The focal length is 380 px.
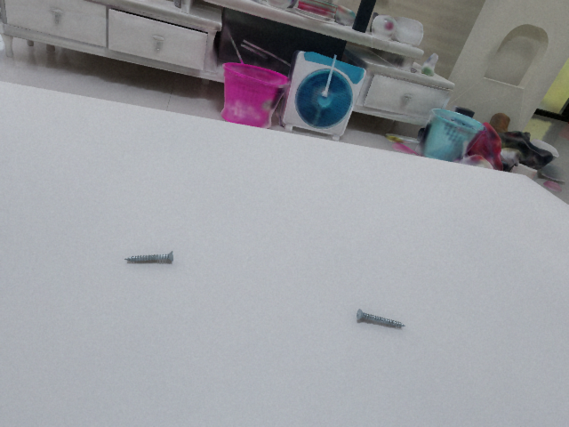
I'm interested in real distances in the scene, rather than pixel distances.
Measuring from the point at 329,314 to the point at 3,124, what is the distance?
0.318 m

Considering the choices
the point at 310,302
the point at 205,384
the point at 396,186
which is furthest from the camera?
the point at 396,186

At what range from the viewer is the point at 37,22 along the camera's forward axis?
1.540 m

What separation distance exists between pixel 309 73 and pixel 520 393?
165.5cm

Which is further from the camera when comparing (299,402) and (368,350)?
(368,350)

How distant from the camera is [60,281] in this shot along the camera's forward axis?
0.674ft

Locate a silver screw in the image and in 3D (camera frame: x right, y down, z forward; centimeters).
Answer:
(360, 312), at (4.8, 6.2, 23.7)

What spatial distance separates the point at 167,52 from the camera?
1.624 meters

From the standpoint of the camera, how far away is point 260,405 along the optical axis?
17.7 cm

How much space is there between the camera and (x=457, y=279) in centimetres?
30.8

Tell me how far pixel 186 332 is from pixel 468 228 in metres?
0.317

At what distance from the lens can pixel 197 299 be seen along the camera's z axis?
220 millimetres

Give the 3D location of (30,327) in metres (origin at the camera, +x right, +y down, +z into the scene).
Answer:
(-0.120, 0.054, 0.179)

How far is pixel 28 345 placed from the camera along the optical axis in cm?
17.2

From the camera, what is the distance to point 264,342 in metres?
0.207

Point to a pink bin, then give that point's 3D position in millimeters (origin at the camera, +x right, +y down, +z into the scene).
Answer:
[266,89], at (-76, -518, 1576)

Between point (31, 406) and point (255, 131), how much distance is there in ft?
1.213

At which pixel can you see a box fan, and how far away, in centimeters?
(308, 101), 177.3 centimeters

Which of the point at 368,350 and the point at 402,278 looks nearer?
the point at 368,350

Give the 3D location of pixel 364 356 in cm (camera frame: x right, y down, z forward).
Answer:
(4.6, 8.2, 21.7)
